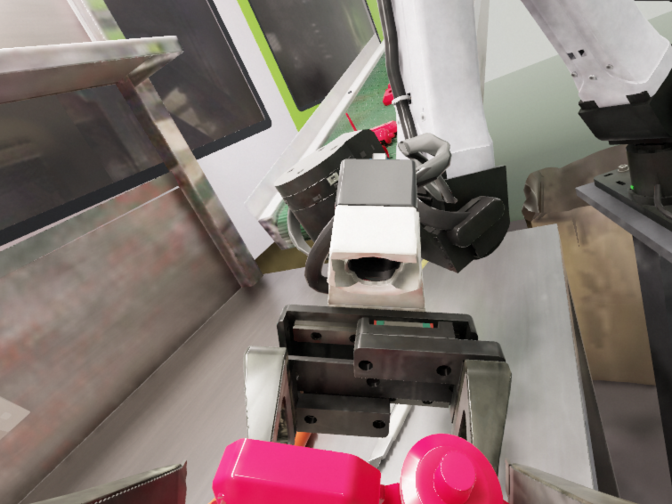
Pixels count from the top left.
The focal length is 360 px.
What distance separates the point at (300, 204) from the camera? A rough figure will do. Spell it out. twenty-three centimetres
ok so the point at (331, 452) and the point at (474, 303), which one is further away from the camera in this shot the point at (474, 303)
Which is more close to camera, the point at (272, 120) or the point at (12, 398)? the point at (12, 398)
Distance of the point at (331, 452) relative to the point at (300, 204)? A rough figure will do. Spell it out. sixteen centimetres
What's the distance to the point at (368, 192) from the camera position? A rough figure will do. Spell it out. thirteen centimetres
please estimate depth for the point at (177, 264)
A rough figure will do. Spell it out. sixty-five centimetres
